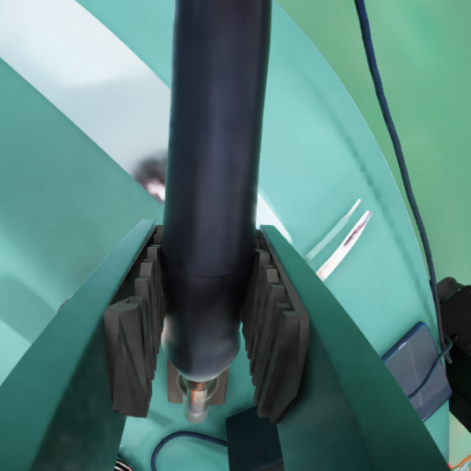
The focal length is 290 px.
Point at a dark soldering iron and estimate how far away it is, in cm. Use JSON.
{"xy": [201, 200], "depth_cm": 4.7}
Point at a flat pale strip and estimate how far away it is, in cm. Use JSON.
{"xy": [126, 89], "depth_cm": 21.5}
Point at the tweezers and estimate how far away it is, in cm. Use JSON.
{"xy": [335, 261], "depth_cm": 24.9}
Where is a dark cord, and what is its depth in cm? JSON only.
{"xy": [365, 25], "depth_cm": 9.7}
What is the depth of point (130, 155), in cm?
23.1
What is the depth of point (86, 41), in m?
0.200
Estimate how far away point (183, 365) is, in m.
0.083
